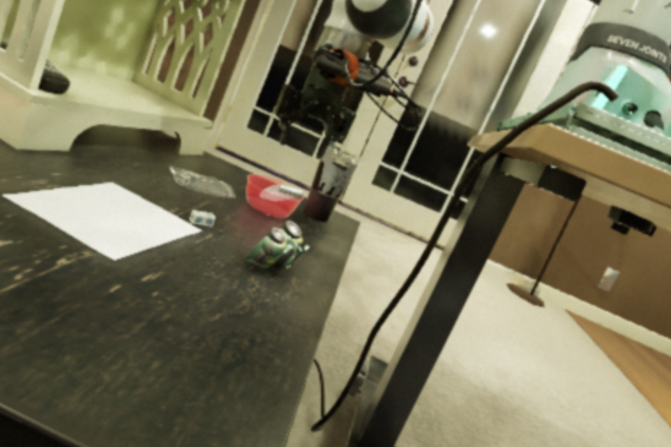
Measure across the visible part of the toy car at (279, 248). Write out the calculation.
Actual span ≈ 8.2 cm
Opposite edges: (259, 269), (299, 228)
Span in the image = √((299 - 259)² + (269 - 228)²) = 57 px
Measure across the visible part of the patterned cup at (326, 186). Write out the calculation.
Actual span ≈ 14.5 cm
Opposite edges: (311, 218), (341, 157)
Span in the image = √((341 - 311)² + (218 - 157)²) = 68 px
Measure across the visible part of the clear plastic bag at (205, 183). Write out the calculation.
Actual span ≈ 11.3 cm
Opposite edges: (173, 175), (234, 191)
Span in the image = √((234 - 173)² + (191 - 175)²) = 63 px
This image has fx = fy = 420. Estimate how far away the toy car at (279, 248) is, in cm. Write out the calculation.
Depth = focal length · actual span / span in the image = 420 · 8.2 / 57 = 60.4 cm
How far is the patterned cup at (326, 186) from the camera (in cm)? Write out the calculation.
Depth = focal length · actual span / span in the image = 420 · 14.5 / 68 = 89.6 cm
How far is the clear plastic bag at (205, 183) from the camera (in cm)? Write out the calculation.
Depth = focal length · actual span / span in the image = 420 · 11.3 / 63 = 75.3 cm
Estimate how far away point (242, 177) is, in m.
0.984
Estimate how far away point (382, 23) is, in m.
0.597
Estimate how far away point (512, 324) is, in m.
1.974
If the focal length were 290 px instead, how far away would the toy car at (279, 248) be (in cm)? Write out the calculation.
Depth = focal length · actual span / span in the image = 290 · 8.2 / 57 = 41.7 cm
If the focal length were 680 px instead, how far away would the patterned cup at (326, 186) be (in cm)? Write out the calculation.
Depth = focal length · actual span / span in the image = 680 · 14.5 / 68 = 145.0 cm
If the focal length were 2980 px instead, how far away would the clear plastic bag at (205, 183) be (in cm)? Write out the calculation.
Depth = focal length · actual span / span in the image = 2980 · 11.3 / 63 = 534.5 cm
